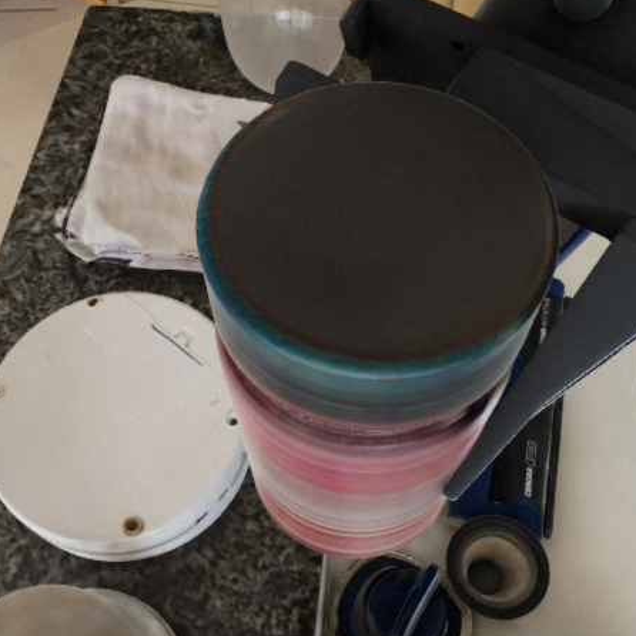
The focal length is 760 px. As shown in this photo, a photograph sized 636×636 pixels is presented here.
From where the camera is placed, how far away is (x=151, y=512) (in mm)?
403

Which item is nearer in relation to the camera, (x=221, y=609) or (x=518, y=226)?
(x=518, y=226)

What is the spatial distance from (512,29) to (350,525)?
0.434 ft

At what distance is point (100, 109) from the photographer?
1.992ft

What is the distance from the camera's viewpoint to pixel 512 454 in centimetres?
58.1

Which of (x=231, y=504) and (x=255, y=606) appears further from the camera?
(x=231, y=504)

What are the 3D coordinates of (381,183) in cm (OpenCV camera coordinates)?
(1.1, -2.4, 13.8)

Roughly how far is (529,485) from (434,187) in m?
0.474

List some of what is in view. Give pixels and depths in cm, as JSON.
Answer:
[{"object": "dark blue vacuum attachment", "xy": [381, 609], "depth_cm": 50.0}, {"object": "round filter", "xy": [485, 563], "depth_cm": 57.9}]

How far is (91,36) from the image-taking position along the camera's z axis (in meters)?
0.646

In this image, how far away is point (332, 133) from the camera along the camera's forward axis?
5.65 inches

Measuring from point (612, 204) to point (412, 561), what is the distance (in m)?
0.453

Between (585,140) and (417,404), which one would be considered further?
(585,140)

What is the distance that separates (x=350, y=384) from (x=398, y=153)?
0.149 ft

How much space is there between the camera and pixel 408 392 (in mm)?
126

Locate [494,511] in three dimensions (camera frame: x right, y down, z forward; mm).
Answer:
(129, 142, 563)

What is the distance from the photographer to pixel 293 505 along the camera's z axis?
20.2cm

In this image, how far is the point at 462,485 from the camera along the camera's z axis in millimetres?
189
